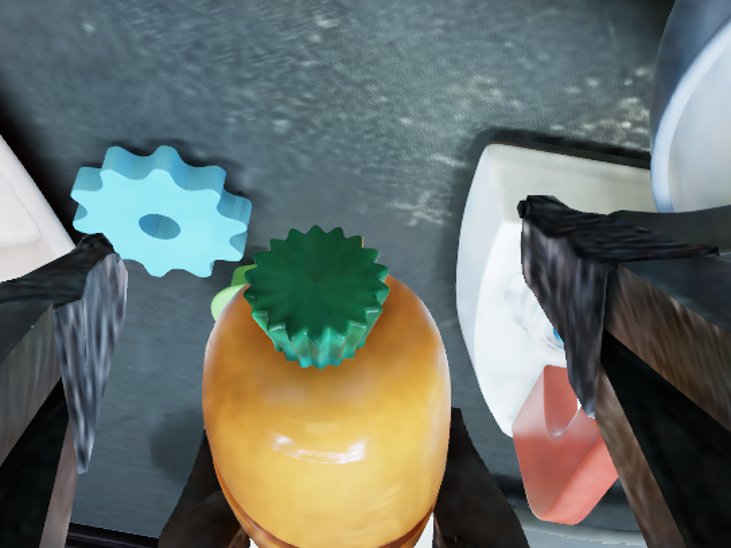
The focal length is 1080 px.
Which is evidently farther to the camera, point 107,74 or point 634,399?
point 107,74

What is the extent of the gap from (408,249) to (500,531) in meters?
0.170

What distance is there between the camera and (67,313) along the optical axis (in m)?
0.123

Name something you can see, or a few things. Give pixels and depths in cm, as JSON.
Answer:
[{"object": "light blue gear", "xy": [137, 203], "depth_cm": 30.7}, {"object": "orange toy carrot", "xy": [319, 348], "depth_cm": 12.7}]

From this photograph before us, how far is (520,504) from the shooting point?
1.552 ft

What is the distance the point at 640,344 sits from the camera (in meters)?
0.120

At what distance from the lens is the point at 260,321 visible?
0.128m

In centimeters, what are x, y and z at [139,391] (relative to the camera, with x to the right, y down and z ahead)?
(-9.0, 4.6, 42.6)

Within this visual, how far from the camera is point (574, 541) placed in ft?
1.430

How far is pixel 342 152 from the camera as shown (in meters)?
0.295

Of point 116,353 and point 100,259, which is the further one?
point 116,353

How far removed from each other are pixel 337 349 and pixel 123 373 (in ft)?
0.989

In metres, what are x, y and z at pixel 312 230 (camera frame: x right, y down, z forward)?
(-0.007, -0.005, 0.134)

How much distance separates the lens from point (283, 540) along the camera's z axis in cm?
15.1

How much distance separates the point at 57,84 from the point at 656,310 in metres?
0.211

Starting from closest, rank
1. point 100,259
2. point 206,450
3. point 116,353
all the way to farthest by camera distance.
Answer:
point 100,259 → point 206,450 → point 116,353

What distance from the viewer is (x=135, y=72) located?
0.277 meters

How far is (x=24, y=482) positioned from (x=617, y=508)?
0.380 m
